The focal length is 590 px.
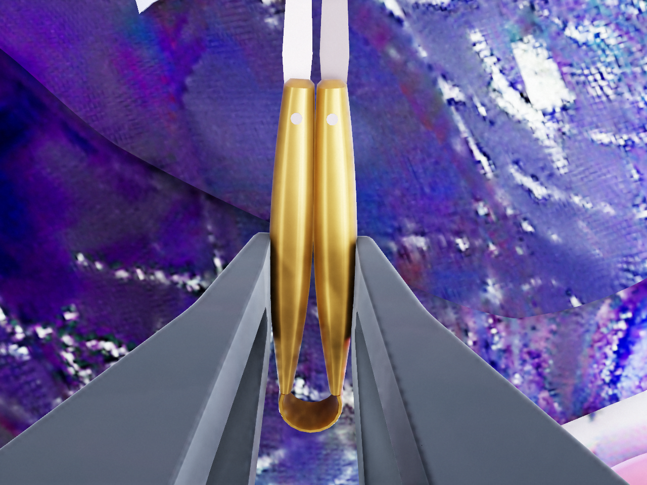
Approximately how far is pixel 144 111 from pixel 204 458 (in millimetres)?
114

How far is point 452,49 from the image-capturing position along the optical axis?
146 mm

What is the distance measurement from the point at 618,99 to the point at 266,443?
0.488 feet

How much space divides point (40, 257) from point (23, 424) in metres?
0.061

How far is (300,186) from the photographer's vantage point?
0.340ft

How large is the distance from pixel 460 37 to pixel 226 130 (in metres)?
0.063

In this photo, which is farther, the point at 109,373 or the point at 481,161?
the point at 481,161

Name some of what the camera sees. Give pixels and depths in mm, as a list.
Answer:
- thread snips (327, 215): 106 mm

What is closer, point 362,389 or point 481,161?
point 362,389

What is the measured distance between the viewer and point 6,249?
179 mm

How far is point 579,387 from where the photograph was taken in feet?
0.610

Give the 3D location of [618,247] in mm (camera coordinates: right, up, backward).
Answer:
(83, -2, -166)

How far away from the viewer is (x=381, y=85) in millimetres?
150

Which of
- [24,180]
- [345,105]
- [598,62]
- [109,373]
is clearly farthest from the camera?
[24,180]

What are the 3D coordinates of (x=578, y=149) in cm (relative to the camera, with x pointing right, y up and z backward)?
(6.7, 2.5, -15.6)

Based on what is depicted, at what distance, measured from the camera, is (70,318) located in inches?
7.30

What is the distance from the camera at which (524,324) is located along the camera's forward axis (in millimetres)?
180

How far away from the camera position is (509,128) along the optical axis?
15.3 centimetres
